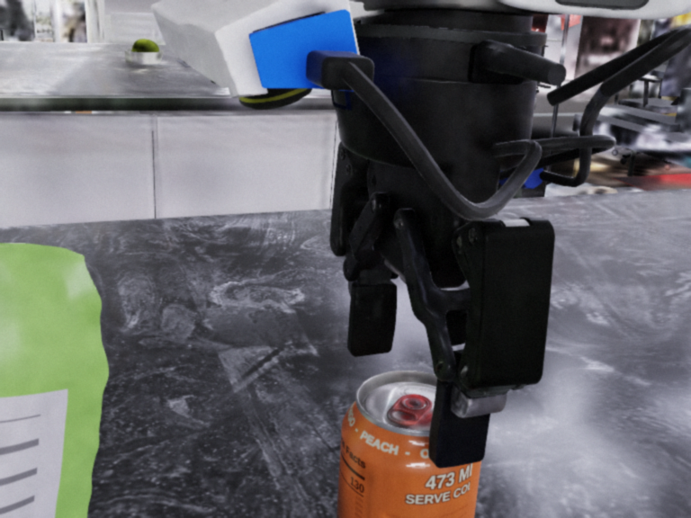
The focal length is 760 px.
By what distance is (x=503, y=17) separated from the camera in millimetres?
262

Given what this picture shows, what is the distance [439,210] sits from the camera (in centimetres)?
27.9

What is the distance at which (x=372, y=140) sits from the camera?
0.905 feet

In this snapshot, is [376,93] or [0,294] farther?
[0,294]

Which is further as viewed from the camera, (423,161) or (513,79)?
(513,79)

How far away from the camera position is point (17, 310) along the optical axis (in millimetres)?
374

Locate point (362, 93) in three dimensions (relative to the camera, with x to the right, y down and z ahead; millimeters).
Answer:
(4, -38, 174)

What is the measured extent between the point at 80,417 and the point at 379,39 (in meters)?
0.26

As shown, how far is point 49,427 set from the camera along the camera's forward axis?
392 mm

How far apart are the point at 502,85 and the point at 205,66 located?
0.342 feet

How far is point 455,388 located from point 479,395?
0.037 ft

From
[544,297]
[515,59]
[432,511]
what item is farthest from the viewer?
[432,511]

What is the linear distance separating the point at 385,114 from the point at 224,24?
52mm

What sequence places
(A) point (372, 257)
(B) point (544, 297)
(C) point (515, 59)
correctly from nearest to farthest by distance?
(C) point (515, 59)
(B) point (544, 297)
(A) point (372, 257)

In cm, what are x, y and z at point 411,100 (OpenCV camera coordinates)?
(2.3, -5.5, 26.4)

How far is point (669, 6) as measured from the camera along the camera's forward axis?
0.23 meters

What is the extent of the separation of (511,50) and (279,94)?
0.07 meters

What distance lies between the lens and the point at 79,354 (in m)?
0.39

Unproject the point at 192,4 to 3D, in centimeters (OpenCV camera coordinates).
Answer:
(-5.4, -9.1, 27.0)

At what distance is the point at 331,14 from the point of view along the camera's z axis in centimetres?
19.2

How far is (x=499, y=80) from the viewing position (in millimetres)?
261

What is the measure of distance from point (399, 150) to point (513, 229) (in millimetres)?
52

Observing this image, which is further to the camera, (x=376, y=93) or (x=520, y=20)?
(x=520, y=20)
